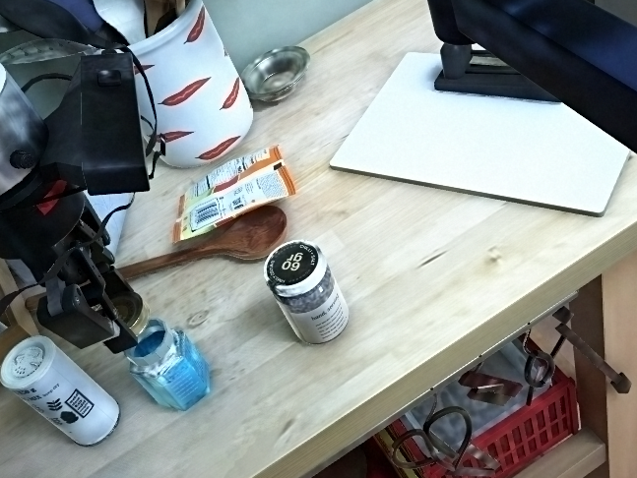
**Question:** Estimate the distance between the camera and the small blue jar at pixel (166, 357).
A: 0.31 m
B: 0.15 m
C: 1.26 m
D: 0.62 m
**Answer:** D

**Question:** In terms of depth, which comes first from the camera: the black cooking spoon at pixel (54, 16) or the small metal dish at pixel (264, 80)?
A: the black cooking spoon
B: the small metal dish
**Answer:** A

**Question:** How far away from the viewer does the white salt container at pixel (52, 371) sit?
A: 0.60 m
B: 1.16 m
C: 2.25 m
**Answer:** A

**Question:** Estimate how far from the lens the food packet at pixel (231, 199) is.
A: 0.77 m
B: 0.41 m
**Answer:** A

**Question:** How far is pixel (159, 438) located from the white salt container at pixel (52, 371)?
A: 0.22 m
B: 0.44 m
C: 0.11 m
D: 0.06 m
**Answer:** C

